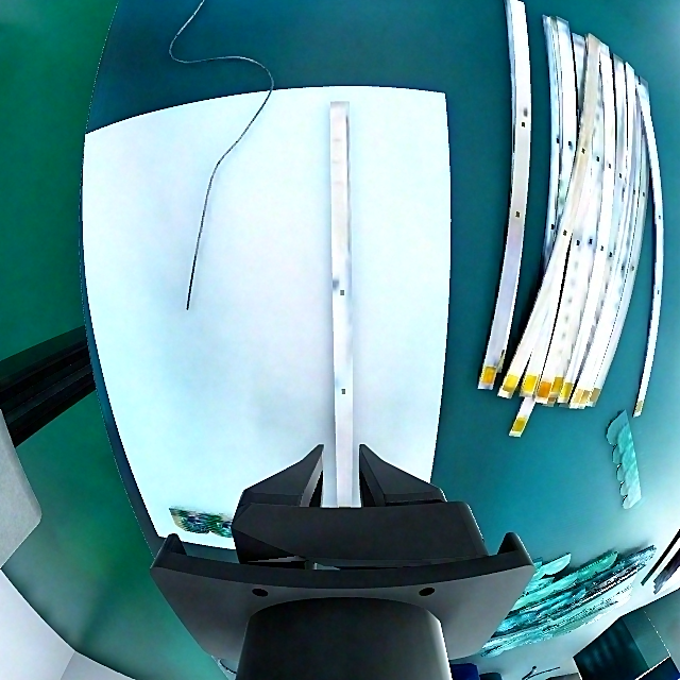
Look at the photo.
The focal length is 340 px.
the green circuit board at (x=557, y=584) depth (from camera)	0.221 meters
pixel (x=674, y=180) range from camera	0.132 meters
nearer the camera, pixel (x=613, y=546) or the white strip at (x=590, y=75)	The white strip at (x=590, y=75)
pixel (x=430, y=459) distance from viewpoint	0.184 meters
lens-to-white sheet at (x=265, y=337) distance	0.165 meters
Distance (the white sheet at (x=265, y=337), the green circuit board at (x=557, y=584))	0.354 meters
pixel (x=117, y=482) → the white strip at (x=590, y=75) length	1.690 meters
